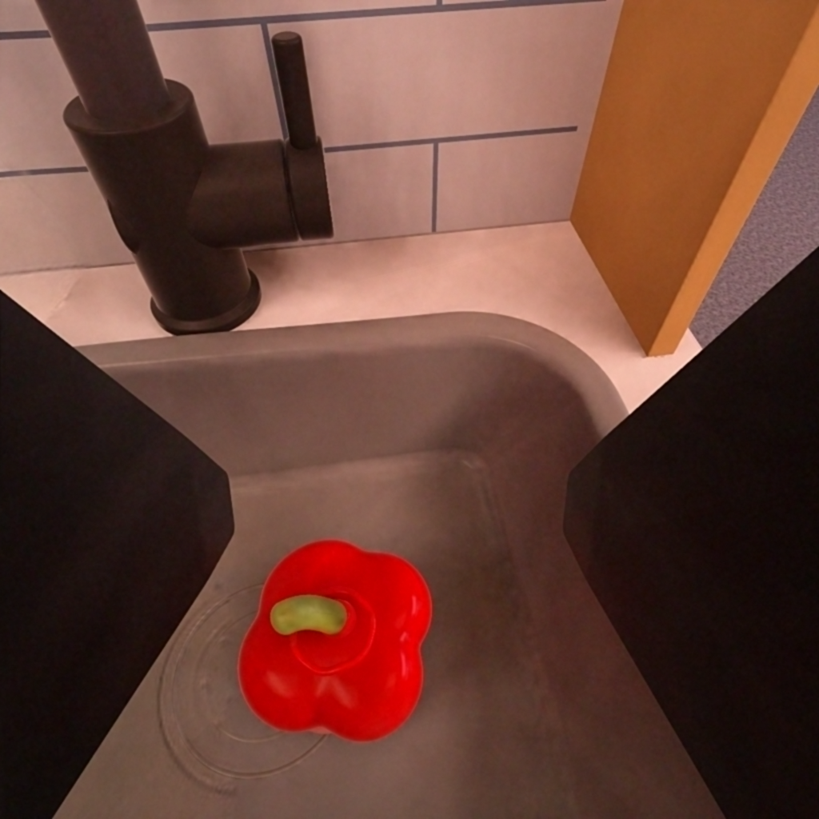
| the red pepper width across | 4.2 cm |
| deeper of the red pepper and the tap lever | The tap lever |
